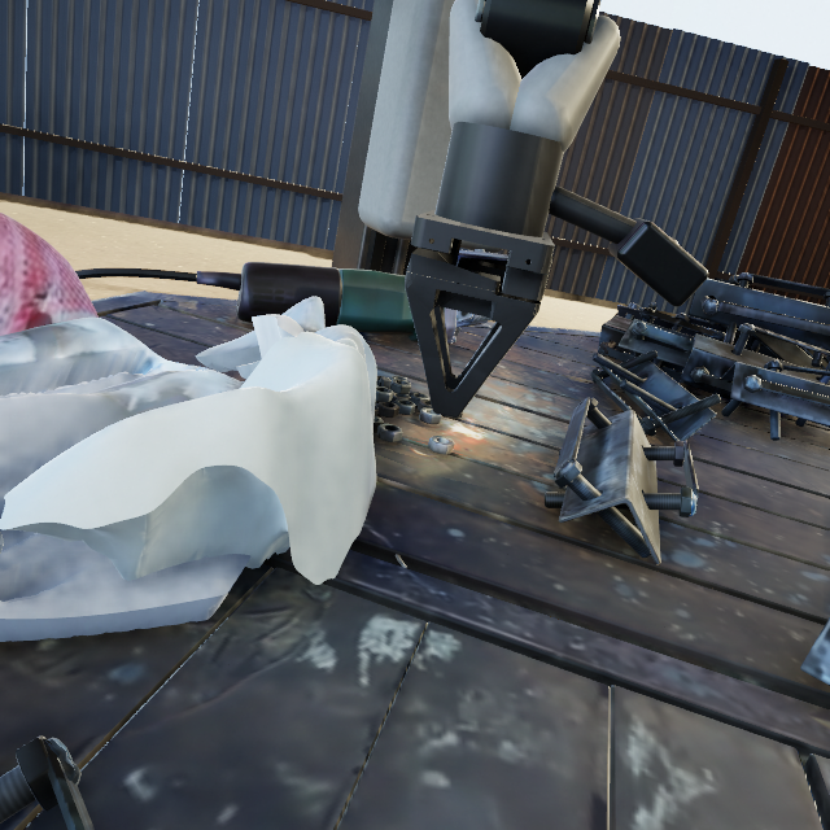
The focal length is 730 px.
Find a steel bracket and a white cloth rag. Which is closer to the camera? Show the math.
Steel bracket: at (763, 392), depth ≈ 57.5 cm
White cloth rag: at (117, 446), depth ≈ 20.5 cm
Depths: 20.5 < 57.5
Closer to the camera: white cloth rag
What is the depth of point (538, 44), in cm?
34.9
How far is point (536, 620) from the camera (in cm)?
27.8
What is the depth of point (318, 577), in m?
0.242
